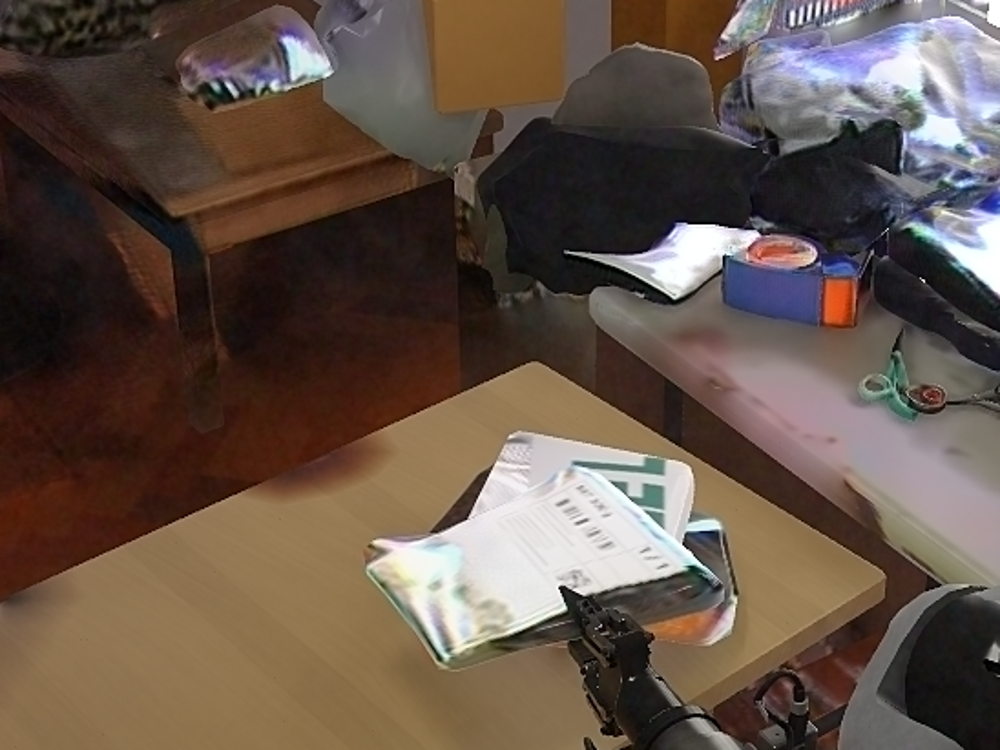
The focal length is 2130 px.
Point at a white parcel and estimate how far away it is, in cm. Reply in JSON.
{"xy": [599, 553], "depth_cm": 173.9}
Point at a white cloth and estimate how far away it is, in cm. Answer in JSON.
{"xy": [683, 254], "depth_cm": 231.1}
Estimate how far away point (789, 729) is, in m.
1.537
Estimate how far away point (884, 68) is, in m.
2.555
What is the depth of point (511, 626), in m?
1.673
